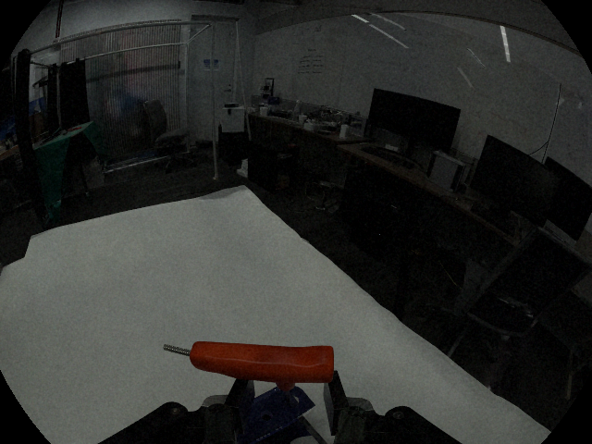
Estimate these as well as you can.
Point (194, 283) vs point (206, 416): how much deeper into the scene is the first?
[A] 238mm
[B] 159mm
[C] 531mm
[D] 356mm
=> A
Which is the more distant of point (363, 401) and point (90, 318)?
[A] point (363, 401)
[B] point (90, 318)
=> B
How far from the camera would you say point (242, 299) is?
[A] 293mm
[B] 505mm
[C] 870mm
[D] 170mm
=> A
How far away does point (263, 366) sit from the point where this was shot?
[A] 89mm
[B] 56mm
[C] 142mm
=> A
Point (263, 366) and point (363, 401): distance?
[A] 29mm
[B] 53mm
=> B
